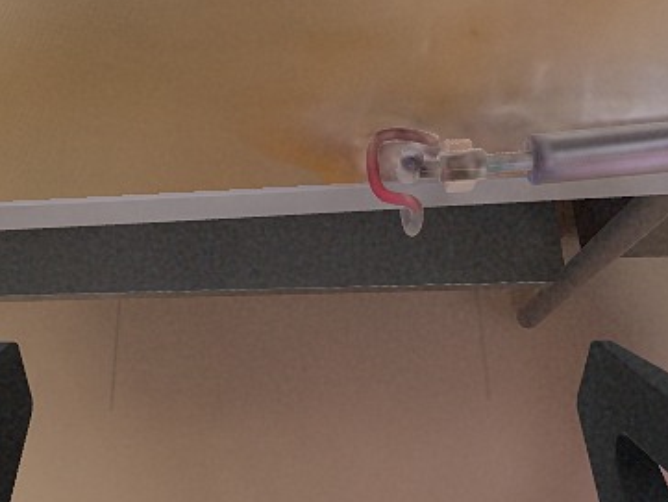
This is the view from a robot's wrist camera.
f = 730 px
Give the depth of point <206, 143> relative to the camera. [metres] 0.433
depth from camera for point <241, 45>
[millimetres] 457
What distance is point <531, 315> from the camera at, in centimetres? 115.8
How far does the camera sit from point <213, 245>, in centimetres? 103.6
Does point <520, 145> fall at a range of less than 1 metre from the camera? Yep
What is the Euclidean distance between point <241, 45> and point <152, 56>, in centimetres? 5.6
